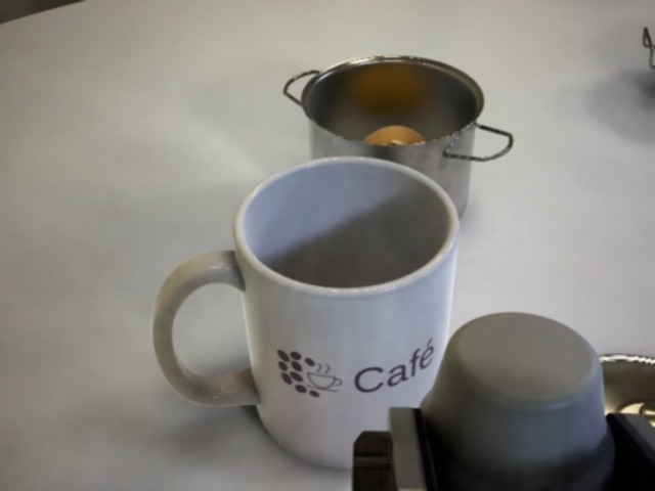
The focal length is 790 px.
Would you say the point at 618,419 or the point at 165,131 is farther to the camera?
the point at 165,131

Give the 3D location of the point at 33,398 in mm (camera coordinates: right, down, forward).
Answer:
(-131, 68, 351)

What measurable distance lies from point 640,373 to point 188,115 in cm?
33.6

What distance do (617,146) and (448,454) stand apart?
15.62 inches

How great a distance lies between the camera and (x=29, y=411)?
34.5 cm

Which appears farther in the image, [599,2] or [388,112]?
[599,2]

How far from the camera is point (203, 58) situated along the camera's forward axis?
60.5 cm

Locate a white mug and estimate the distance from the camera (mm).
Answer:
[369,320], 263 mm

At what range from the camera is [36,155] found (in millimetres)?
505

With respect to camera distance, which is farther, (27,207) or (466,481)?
(27,207)

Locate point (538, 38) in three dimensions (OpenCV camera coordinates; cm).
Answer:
(16.5, -16.2, 61.6)

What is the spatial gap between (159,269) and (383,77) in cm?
16.7

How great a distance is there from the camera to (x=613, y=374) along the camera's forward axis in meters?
0.341

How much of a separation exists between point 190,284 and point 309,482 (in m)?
0.097

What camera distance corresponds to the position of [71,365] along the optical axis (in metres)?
0.365

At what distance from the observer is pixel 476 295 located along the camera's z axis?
1.293ft

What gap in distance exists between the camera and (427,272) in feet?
0.862

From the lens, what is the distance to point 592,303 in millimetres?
387
